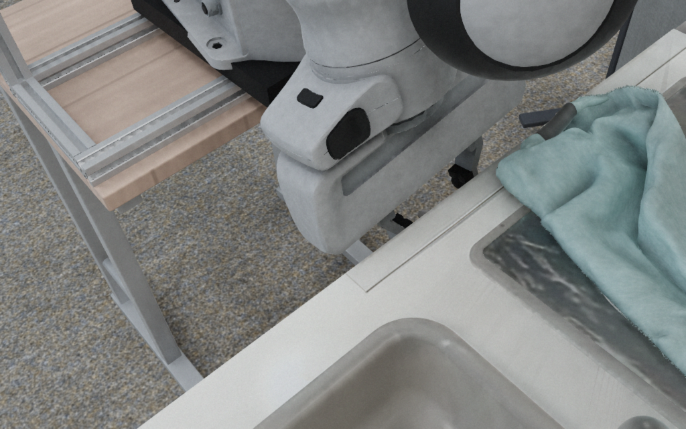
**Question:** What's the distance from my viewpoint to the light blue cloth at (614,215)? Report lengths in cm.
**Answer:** 47.0 centimeters

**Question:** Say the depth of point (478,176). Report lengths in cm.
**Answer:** 51.2 centimeters

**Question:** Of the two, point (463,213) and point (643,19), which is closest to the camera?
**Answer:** point (463,213)

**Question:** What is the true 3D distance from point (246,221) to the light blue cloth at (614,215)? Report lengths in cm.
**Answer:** 78.6 centimeters

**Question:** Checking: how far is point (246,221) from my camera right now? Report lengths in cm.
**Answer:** 117.6 centimeters

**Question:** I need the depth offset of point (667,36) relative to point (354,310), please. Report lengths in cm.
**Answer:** 16.1 centimeters

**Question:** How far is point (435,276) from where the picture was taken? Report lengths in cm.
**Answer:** 45.7 centimeters

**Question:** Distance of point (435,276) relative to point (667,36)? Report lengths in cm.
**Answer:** 32.9 centimeters

